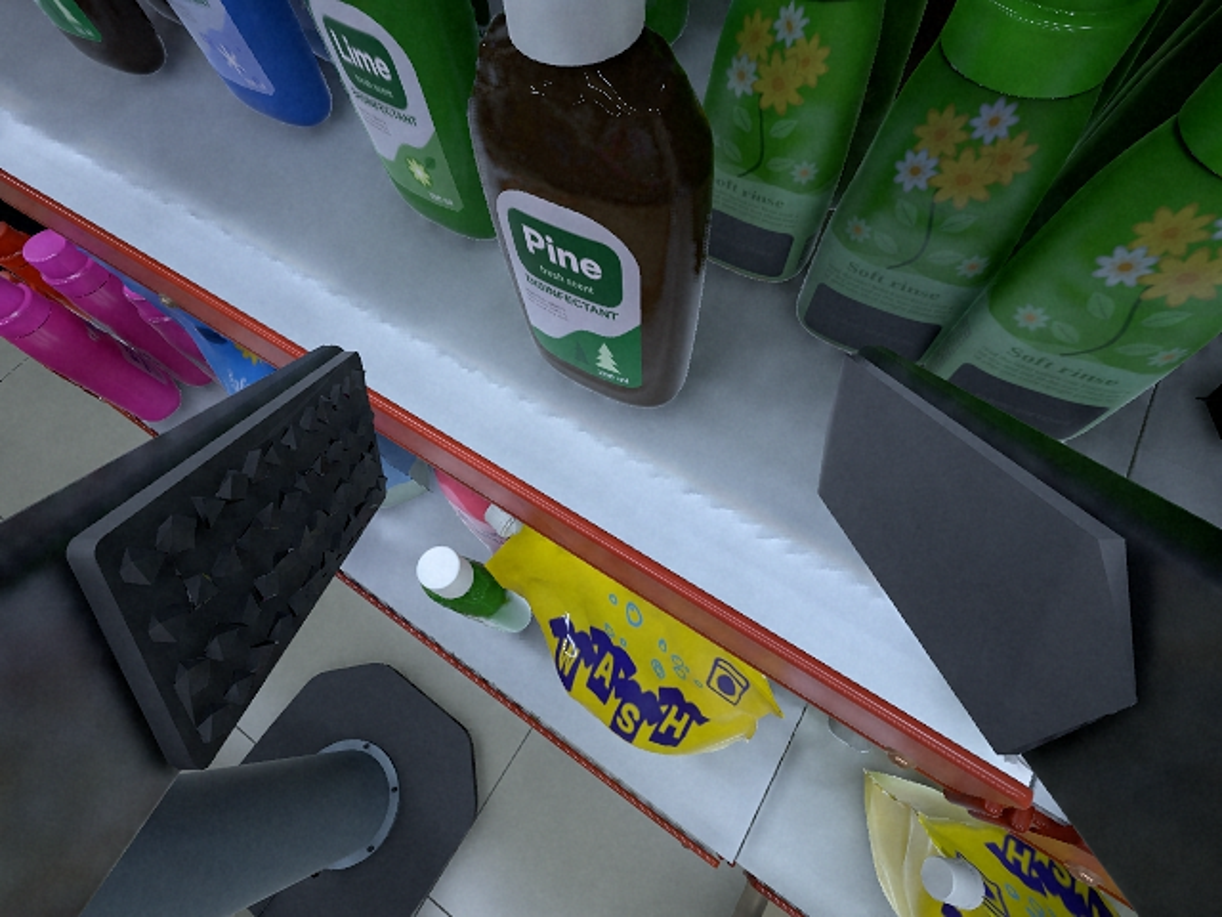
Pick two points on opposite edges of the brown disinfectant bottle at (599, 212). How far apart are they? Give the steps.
Real size ≈ 6.8 cm
Edge pixels: (487, 203), (710, 221)
Size in the image = √((710 − 487)² + (221 − 203)²) = 224 px
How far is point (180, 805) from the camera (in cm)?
62.1
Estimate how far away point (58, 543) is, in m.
0.040
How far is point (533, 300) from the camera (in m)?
0.204
